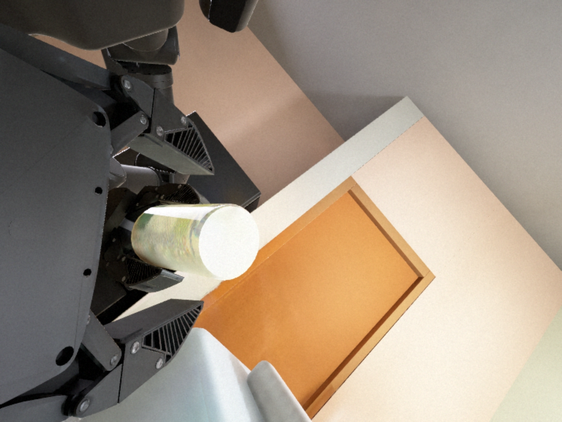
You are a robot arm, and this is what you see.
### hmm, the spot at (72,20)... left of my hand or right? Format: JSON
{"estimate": "left"}

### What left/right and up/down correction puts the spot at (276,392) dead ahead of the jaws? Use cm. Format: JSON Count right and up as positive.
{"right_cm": 5.5, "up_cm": -12.9}

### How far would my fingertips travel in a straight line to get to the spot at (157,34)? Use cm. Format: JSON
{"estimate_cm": 43.1}

